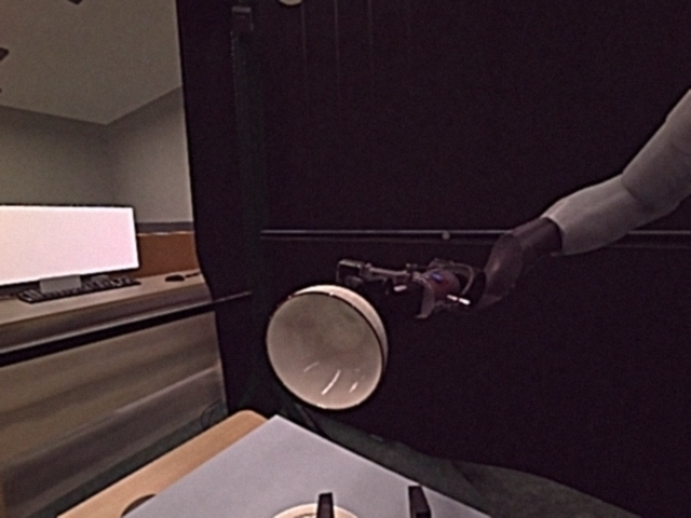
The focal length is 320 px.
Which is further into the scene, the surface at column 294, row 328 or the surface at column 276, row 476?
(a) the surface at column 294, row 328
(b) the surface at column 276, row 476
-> (b) the surface at column 276, row 476
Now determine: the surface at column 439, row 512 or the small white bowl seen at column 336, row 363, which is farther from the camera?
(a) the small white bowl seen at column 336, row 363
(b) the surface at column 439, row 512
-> (b) the surface at column 439, row 512
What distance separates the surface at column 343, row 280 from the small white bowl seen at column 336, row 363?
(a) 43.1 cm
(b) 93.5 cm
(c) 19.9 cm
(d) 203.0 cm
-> (c) 19.9 cm
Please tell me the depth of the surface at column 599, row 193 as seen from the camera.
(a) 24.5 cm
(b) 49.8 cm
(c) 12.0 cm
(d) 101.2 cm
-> (b) 49.8 cm
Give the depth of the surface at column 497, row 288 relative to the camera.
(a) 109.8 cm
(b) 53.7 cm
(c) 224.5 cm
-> (b) 53.7 cm
